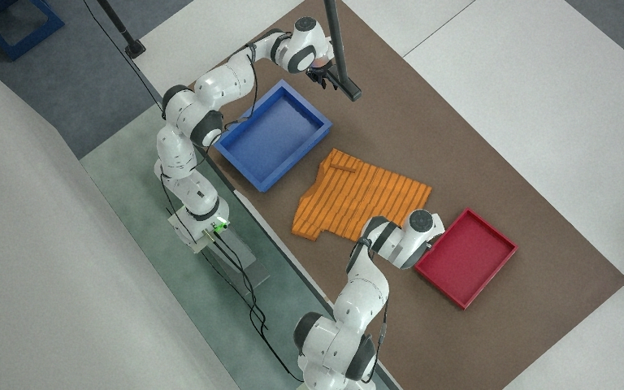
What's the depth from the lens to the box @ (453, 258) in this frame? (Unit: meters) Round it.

Maybe 2.3 meters.

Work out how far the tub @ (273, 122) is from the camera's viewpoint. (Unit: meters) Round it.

Approximately 2.5 meters.

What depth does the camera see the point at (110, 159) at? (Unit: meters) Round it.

Approximately 3.4 meters.

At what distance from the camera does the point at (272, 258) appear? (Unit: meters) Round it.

About 3.2 meters from the camera.

